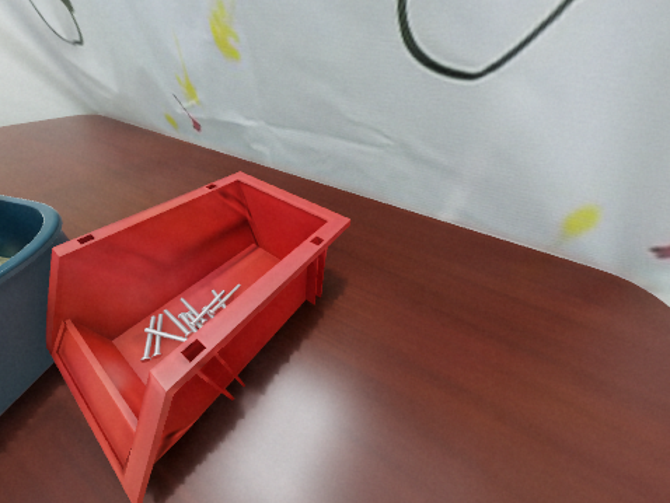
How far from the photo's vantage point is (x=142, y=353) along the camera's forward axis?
124mm

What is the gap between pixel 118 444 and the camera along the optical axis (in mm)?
84

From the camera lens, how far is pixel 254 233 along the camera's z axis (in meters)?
0.19

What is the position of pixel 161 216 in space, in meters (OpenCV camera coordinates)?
(-0.116, -0.023, 0.127)

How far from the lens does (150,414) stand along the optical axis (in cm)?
6.7

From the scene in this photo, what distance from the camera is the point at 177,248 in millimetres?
142

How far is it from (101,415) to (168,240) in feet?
0.32

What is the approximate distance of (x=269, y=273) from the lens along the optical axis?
3.99 inches

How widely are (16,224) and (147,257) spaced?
0.10m

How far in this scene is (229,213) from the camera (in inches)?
6.64

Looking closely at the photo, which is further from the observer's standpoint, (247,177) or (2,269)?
(247,177)

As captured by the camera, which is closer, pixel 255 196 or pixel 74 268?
pixel 74 268

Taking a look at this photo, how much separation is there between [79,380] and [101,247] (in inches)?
2.75

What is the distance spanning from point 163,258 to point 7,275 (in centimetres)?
6.0

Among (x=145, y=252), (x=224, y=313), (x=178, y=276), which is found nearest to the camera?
(x=224, y=313)

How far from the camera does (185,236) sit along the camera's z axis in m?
0.14

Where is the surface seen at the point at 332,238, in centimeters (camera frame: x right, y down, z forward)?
(-0.6, -0.8, 12.8)

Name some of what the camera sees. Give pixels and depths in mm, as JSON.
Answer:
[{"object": "red plastic bin", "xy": [86, 313], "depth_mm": 111}]
